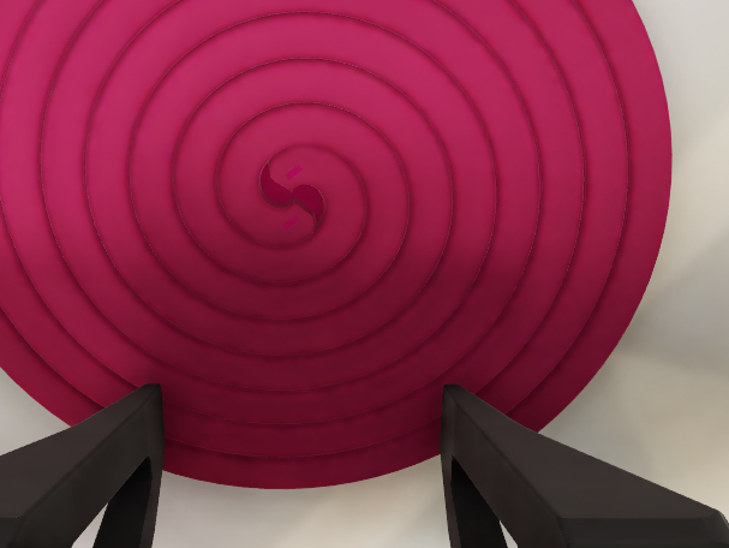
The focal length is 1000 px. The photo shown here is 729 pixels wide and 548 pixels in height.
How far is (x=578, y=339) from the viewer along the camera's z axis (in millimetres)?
182

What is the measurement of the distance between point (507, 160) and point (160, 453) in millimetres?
81

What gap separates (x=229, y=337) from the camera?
178mm

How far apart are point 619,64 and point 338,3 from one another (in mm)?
46

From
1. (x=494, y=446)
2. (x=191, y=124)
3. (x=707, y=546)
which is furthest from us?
(x=191, y=124)

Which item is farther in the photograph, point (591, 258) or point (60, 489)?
point (591, 258)

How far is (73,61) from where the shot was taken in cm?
15.5

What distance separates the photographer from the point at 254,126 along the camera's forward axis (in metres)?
0.161

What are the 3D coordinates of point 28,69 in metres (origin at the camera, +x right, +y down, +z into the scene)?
(-0.053, -0.032, 0.155)

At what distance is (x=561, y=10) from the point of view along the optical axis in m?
0.155

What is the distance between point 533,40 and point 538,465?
0.067 metres

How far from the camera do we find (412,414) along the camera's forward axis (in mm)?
187

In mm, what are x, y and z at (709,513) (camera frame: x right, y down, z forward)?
(37, 26, 112)

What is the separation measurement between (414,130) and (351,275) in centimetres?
2.8

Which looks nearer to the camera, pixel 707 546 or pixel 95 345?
pixel 707 546

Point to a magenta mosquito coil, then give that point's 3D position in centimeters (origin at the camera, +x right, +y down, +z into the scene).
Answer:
[172, 191], at (-3.2, -1.4, 16.6)

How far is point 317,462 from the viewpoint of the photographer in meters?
0.190

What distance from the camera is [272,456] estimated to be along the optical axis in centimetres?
19.0
